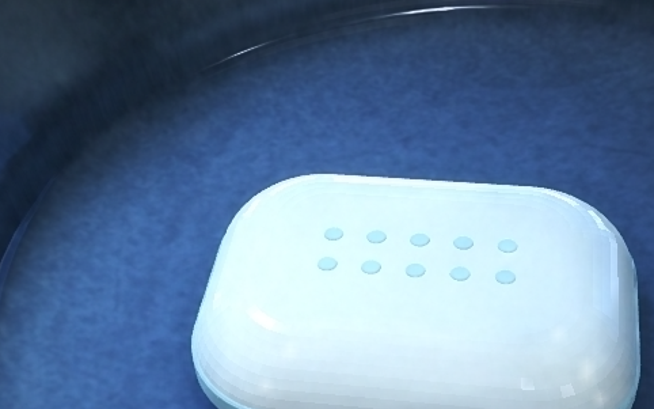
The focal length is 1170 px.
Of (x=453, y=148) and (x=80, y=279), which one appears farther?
(x=453, y=148)

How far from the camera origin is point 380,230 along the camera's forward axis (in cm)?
16.3

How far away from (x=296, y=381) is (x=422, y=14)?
3.56 inches

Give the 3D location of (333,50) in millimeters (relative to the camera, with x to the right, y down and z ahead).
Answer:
(1, -28, 213)

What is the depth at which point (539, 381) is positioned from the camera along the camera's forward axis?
5.69 inches

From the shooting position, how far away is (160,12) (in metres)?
0.201

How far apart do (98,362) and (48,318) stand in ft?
0.036

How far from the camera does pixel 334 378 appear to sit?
148mm

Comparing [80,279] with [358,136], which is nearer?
[80,279]

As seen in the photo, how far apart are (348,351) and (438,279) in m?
0.017

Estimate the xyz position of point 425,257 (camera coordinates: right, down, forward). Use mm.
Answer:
(13, 7, 158)

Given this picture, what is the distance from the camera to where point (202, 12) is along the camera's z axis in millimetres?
205

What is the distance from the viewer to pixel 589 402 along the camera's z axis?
146mm

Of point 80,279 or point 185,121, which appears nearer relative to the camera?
point 80,279

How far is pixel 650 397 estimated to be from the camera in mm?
158

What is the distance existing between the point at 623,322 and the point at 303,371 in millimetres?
43

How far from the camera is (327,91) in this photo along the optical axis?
20.9cm
